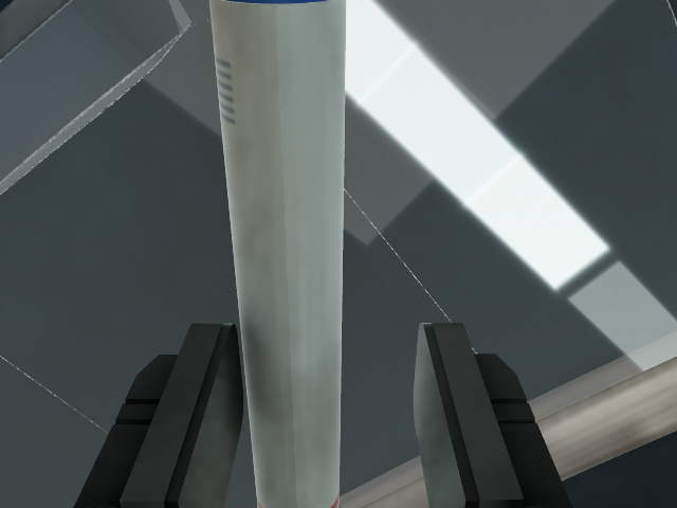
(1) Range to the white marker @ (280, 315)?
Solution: Looks like 95 millimeters.
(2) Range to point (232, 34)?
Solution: Looks like 74 millimeters.
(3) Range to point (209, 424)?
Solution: Looks like 82 millimeters.
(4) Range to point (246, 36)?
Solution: Looks like 73 millimeters.
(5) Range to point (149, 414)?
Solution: Looks like 85 millimeters.
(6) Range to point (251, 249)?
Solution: Looks like 90 millimeters.
